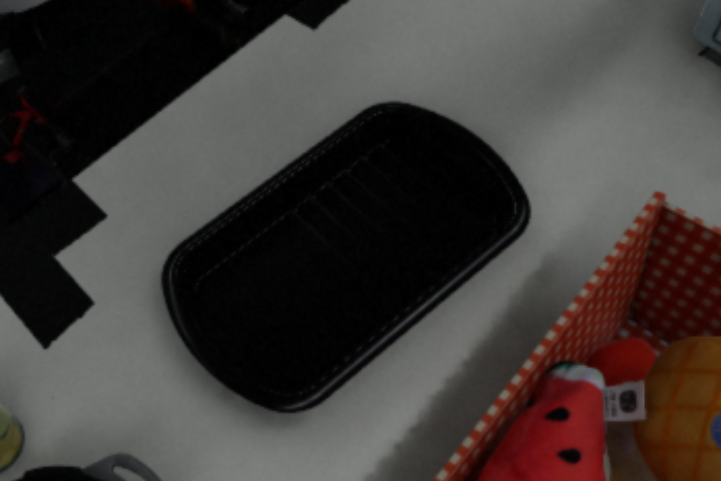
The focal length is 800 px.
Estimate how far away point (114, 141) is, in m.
0.72
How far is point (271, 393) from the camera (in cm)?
49.2
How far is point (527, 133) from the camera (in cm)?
61.0
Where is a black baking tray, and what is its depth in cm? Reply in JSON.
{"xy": [358, 195], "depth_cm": 59.5}
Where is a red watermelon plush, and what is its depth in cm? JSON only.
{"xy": [550, 471], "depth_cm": 37.5}
